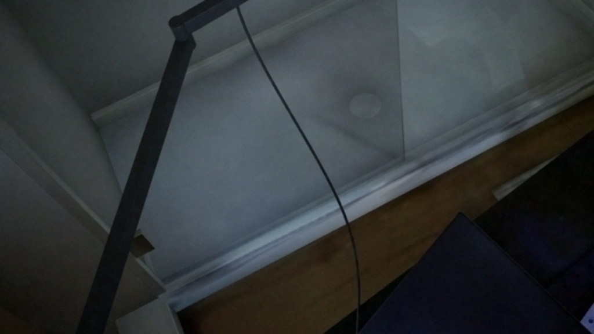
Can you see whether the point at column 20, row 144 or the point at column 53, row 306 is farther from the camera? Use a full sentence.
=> Looking at the point at column 20, row 144 and the point at column 53, row 306, the one further back is the point at column 53, row 306.
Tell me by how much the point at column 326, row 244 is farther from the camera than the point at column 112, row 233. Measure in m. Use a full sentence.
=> Compared with the point at column 112, row 233, the point at column 326, row 244 is farther from the lens by 1.22 meters.
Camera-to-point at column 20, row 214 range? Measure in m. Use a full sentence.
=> The image puts the point at column 20, row 214 at a depth of 1.26 meters.
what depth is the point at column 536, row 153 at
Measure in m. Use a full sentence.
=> The point at column 536, row 153 appears at a camera distance of 1.91 meters.
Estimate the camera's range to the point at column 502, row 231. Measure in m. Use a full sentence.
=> From the lens, the point at column 502, row 231 is about 1.00 meters away.
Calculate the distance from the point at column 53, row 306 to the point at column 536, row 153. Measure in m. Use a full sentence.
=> The 3D distance between the point at column 53, row 306 and the point at column 536, row 153 comes to 1.44 meters.
